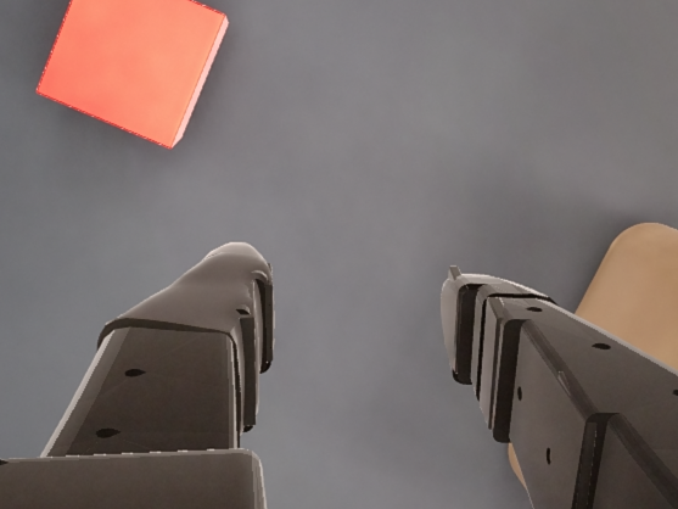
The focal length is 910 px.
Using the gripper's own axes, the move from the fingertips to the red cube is 3 cm to the left, 1 cm up and 9 cm forward.
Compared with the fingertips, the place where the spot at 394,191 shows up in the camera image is higher.
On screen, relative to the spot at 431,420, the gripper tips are higher.
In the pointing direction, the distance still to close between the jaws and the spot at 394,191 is 11 cm.
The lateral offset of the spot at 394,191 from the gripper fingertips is 2 cm to the right.
